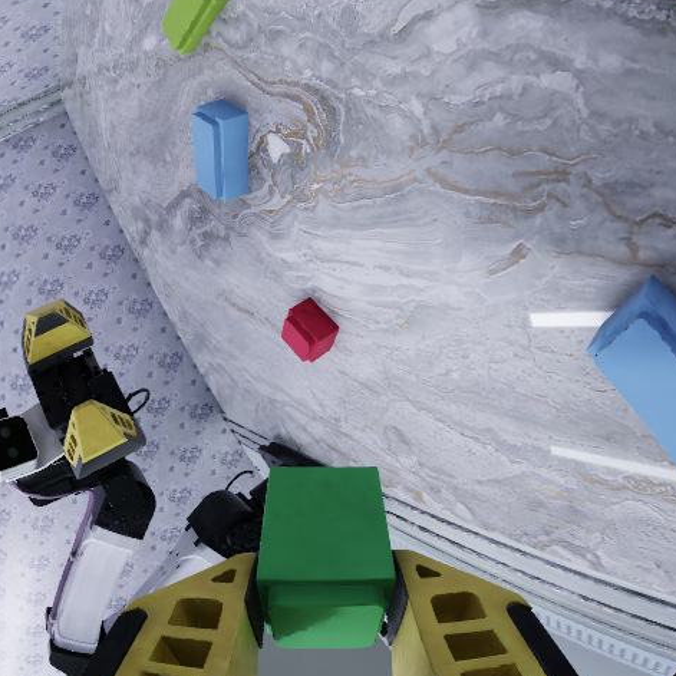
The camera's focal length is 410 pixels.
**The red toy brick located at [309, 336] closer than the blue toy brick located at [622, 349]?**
no

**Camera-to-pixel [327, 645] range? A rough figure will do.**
9cm

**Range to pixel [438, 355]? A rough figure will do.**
22cm

